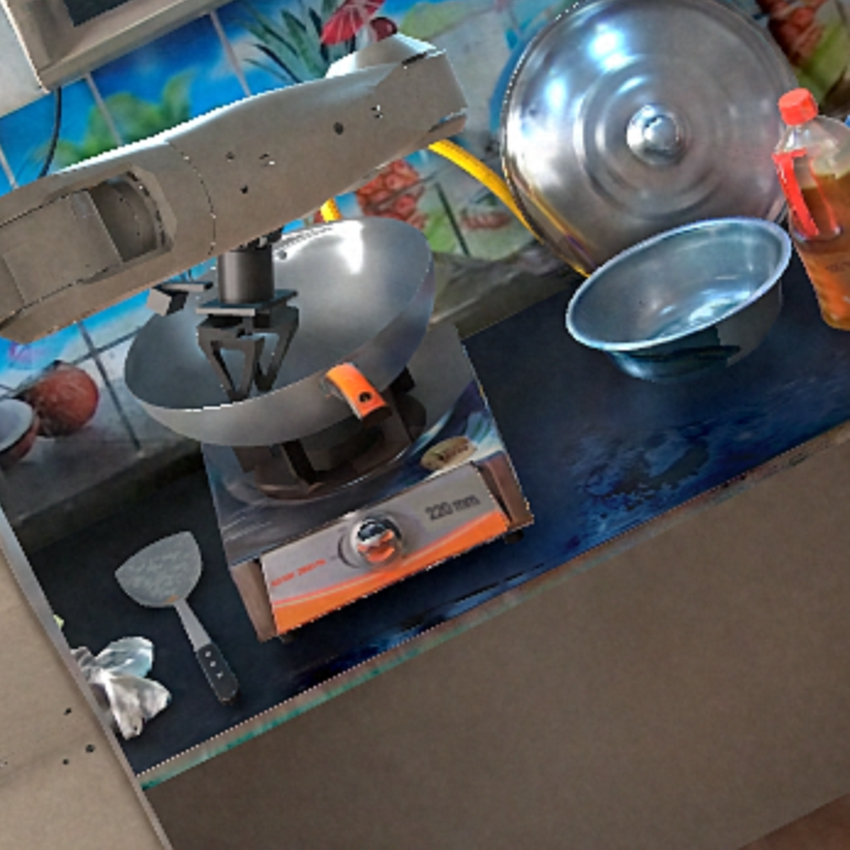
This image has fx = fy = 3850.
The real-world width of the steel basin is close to 0.22 meters.
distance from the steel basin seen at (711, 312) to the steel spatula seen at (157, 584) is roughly 0.65 meters
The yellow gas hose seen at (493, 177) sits 4.18 meters from the camera.
